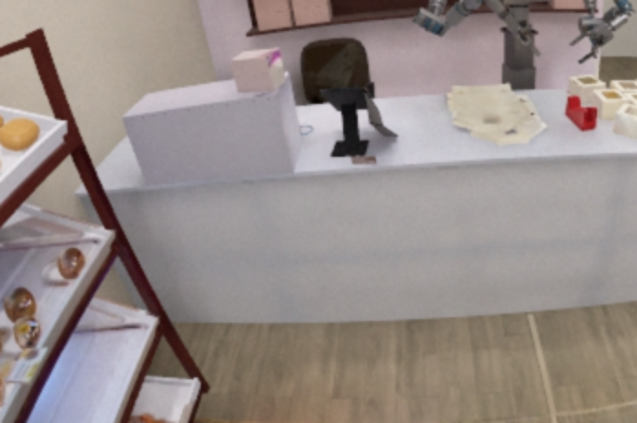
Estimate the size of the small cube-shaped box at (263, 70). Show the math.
Physical span ~ 17.5 cm
Edges: (233, 74), (282, 68)
Span in pixels = sqrt((282 - 233)**2 + (74 - 68)**2) = 49 px
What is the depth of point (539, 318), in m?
2.124
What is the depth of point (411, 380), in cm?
195.0
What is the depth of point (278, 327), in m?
2.283
